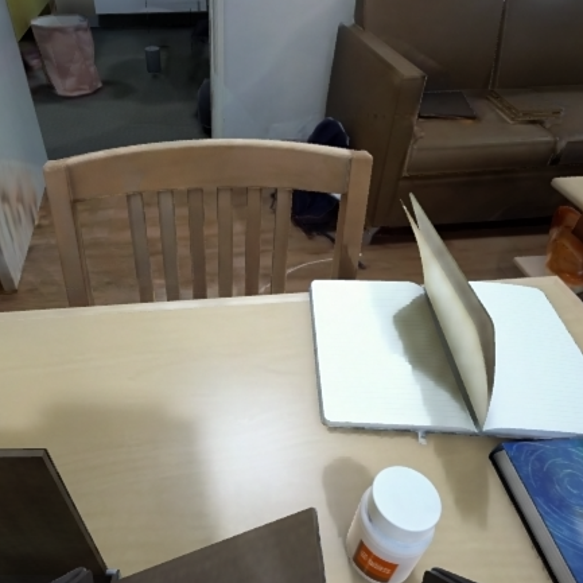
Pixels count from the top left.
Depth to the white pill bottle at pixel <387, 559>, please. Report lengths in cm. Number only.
34.2
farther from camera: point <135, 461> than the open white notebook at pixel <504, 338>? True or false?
false
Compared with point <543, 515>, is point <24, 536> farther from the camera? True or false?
false
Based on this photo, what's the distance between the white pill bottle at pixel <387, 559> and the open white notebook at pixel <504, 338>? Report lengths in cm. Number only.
30.5
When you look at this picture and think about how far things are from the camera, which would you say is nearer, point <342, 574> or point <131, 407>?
point <342, 574>
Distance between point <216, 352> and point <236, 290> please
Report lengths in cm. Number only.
124.5
